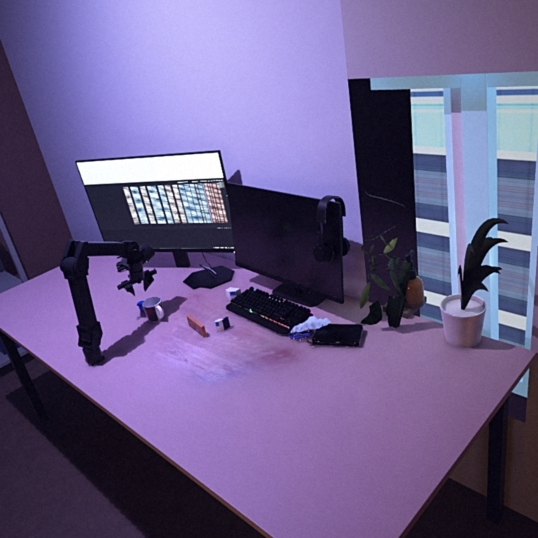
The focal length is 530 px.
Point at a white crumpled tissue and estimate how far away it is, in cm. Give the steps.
Location: (308, 324)
Edges: (295, 326), (329, 319)
Size in the image = √((329 - 295)² + (326 - 319)²) = 35 px
True size ≈ 12.2 cm
Distance = focal length · true size / size in the image = 530 · 12.2 / 35 = 184.7 cm
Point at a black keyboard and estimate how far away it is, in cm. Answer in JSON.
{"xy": [277, 315], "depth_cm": 198.3}
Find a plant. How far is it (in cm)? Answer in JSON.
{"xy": [466, 323], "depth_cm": 163.1}
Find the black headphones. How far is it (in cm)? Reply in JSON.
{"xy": [326, 256], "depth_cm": 177.9}
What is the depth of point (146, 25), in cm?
224.5
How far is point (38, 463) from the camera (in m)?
2.613
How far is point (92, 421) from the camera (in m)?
2.829
